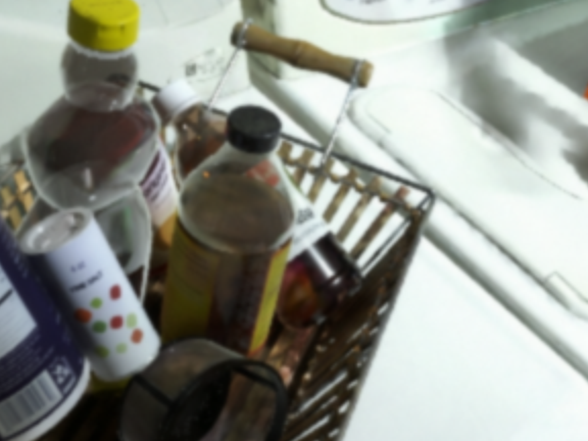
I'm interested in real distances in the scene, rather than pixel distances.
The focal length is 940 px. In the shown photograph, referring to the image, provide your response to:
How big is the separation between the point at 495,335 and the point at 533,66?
411 mm

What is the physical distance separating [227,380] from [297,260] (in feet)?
0.301

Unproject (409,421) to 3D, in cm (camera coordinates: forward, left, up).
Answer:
(62.6, -7.7, -13.4)

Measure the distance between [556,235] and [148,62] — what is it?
375mm

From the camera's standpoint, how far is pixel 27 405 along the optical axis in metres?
0.474

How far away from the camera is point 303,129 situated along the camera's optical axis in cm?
88.1

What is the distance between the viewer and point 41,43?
0.734 meters

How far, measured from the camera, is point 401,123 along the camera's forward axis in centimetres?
86.1

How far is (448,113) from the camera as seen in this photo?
88.9cm

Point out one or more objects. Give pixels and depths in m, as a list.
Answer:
- small shaker (107, 301): 0.495 m
- white lid panel (433, 152): 0.836 m
- basket (282, 352): 0.639 m
- bottle (227, 213): 0.514 m

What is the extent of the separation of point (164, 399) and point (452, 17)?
65.3 cm

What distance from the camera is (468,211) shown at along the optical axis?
2.580ft

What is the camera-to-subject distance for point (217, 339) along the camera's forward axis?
22.52 inches

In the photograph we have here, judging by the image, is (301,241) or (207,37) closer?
(301,241)

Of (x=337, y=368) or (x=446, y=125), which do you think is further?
(x=446, y=125)

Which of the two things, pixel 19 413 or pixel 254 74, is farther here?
pixel 254 74

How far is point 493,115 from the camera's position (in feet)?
3.007

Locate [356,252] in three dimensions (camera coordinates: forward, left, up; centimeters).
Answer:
(67.3, -4.5, -2.3)
